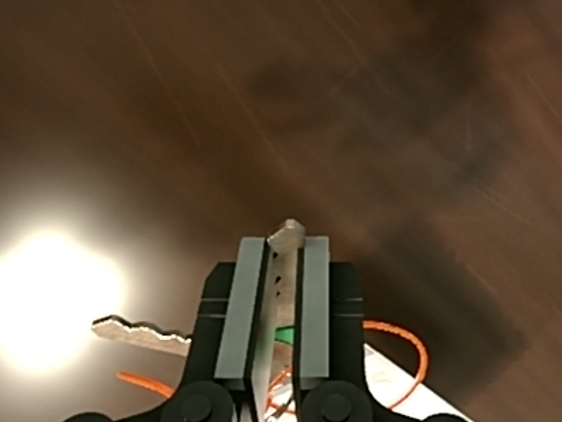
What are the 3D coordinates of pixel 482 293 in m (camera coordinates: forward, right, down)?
(0.225, 0.074, 0.031)

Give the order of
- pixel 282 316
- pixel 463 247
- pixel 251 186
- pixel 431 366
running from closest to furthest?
pixel 282 316 → pixel 251 186 → pixel 463 247 → pixel 431 366

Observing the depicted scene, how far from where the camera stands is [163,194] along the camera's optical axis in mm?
189

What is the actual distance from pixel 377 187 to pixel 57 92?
0.10 m

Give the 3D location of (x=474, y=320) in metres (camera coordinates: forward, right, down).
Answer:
(0.230, 0.073, 0.041)

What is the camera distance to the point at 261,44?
0.17 m

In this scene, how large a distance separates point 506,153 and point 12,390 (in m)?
0.18

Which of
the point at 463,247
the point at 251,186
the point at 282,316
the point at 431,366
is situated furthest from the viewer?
the point at 431,366

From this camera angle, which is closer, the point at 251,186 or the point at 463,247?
the point at 251,186

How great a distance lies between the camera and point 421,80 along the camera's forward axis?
0.609ft

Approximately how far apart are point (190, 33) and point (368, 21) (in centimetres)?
5.0

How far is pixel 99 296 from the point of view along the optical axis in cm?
20.1

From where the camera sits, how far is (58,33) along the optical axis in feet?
0.54

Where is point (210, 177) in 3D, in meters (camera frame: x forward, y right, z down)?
(0.189, -0.021, -0.010)

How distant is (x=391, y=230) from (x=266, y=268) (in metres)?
0.09

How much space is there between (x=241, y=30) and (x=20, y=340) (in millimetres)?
117

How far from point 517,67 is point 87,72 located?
0.13m

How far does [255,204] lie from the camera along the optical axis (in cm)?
19.5

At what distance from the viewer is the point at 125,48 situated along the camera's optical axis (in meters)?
0.17

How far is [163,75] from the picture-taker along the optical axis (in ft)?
0.57

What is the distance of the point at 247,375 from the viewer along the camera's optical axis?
4.44 inches

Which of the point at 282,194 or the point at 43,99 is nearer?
the point at 43,99
